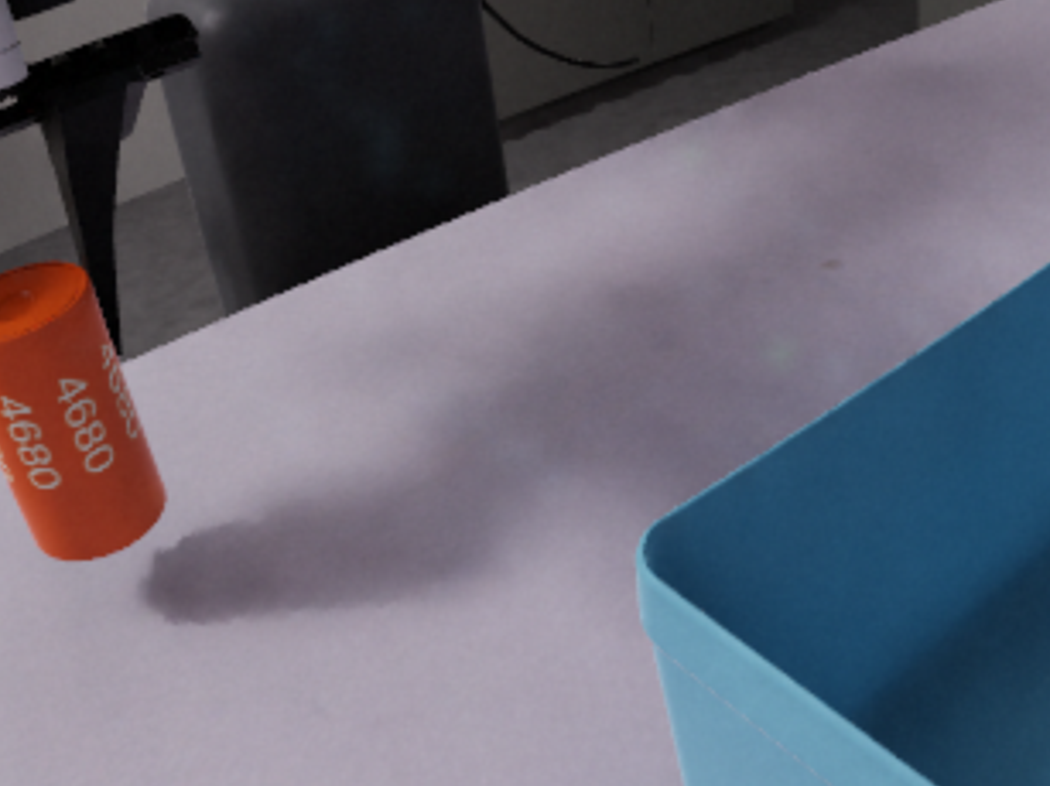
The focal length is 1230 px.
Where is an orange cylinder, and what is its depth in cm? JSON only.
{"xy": [15, 333], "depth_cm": 32.2}
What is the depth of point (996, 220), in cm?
51.8
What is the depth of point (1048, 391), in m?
0.304
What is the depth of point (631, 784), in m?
0.303
